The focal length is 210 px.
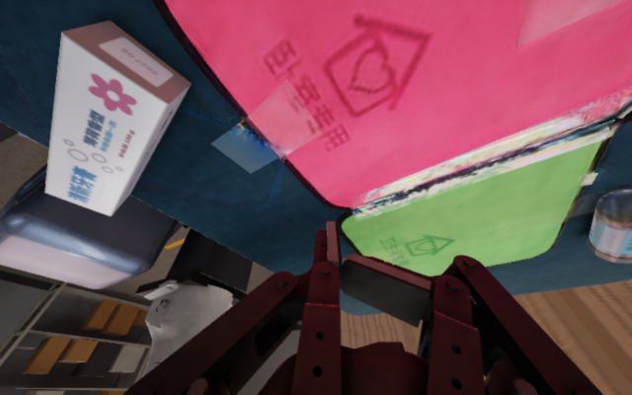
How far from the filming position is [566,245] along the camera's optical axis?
358 mm

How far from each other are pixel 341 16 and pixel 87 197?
0.975ft

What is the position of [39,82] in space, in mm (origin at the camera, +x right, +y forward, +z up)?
(-233, 176, 97)

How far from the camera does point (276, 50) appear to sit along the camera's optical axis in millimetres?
155

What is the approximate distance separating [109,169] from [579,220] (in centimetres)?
59.0

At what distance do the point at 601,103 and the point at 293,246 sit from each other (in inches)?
15.01

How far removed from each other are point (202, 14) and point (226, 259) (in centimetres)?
50.2

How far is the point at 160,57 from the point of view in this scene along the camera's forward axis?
0.532 feet

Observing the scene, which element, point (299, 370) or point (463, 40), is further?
point (463, 40)

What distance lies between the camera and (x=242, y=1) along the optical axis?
13.6 centimetres

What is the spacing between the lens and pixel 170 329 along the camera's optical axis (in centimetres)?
41.7

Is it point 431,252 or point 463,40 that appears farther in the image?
point 431,252

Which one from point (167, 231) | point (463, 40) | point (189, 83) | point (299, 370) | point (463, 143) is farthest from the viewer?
point (167, 231)

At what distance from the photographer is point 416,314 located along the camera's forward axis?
90 millimetres

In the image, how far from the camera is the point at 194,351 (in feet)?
0.206

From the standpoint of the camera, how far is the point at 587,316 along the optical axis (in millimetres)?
696

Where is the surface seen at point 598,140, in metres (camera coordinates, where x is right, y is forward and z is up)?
(0.278, 0.206, 0.056)
